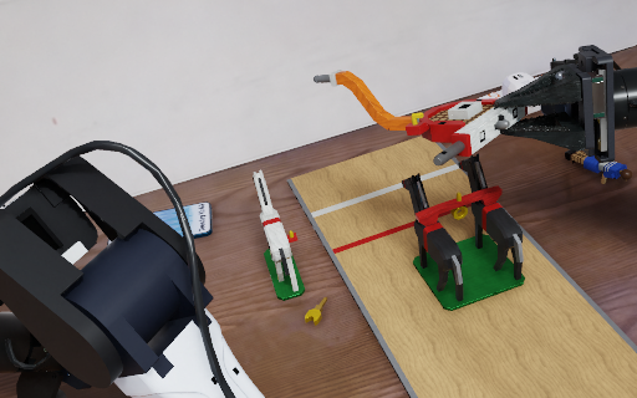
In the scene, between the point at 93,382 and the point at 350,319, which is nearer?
the point at 93,382

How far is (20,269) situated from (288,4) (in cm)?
75.6

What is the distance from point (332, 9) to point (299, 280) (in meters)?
0.430

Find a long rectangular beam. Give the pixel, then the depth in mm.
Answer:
[467, 143], 639 mm

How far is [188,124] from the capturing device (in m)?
1.131

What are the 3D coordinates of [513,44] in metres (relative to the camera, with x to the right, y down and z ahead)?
(0.337, -0.268, 1.239)

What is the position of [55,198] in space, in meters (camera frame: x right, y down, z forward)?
(-0.173, 0.000, 0.471)

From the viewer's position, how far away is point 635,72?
0.666 m

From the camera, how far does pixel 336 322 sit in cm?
89.2

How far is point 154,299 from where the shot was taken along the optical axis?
435 millimetres

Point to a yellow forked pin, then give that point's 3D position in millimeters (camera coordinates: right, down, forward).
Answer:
(317, 317), at (-1, 148, 891)

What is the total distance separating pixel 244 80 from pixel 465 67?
15.35 inches

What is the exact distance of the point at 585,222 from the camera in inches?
38.25

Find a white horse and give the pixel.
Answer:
(279, 241)

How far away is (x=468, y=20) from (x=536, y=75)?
0.194 metres

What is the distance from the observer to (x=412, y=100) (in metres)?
1.237

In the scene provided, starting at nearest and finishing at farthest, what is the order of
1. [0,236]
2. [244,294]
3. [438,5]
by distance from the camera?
[0,236]
[244,294]
[438,5]

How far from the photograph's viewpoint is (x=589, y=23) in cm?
126.5

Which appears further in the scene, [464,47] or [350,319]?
[464,47]

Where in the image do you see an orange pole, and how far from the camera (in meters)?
(385,118), 0.760 meters

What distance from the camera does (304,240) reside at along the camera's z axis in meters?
1.024
